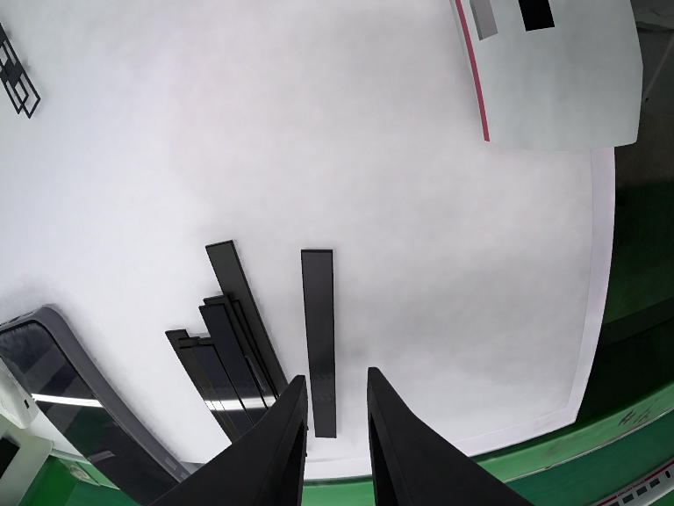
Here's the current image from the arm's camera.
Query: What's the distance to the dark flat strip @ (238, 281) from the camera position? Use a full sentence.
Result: Measured from the camera, the dark flat strip @ (238, 281) is 10.0 centimetres away.
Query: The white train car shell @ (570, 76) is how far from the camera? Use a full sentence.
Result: From the viewpoint of this photo, the white train car shell @ (570, 76) is 4.3 centimetres away.
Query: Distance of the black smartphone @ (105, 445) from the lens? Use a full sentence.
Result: Relative to the camera, the black smartphone @ (105, 445) sits at a depth of 13.7 centimetres.
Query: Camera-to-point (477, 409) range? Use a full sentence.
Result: Seen from the camera, point (477, 409) lies at a depth of 12.3 centimetres.
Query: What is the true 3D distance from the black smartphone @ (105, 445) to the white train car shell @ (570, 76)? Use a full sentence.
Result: The distance of the black smartphone @ (105, 445) from the white train car shell @ (570, 76) is about 23.6 centimetres.
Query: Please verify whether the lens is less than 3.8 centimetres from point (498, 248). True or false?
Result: False.
